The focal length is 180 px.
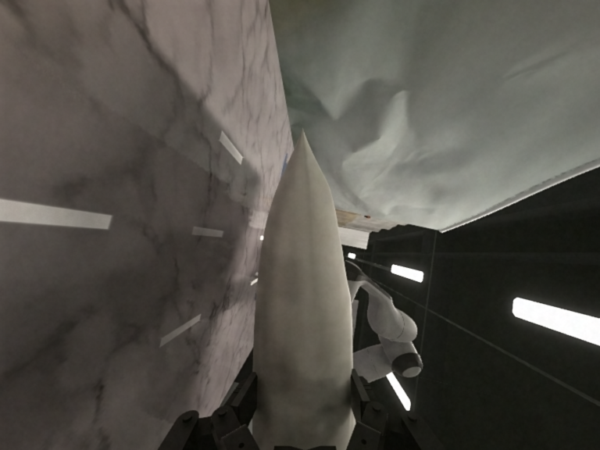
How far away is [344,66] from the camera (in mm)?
534

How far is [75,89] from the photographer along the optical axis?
0.087 metres

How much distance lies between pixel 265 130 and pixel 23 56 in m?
0.296

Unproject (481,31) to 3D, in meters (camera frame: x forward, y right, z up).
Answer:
(0.397, 0.393, 0.418)

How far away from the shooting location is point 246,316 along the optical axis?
457 millimetres

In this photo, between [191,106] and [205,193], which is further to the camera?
[205,193]

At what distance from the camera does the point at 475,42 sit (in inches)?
16.47

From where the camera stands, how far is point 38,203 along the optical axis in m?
0.082

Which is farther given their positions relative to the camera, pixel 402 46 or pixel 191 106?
pixel 402 46

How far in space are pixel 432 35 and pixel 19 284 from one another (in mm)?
719

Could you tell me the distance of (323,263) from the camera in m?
0.138

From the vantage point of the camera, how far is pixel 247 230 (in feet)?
1.146

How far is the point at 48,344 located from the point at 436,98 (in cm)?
86.7

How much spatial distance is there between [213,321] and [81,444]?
16.0cm

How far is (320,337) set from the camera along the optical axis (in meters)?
0.125

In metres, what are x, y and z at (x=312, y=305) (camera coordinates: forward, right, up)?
(0.126, 0.008, -0.056)
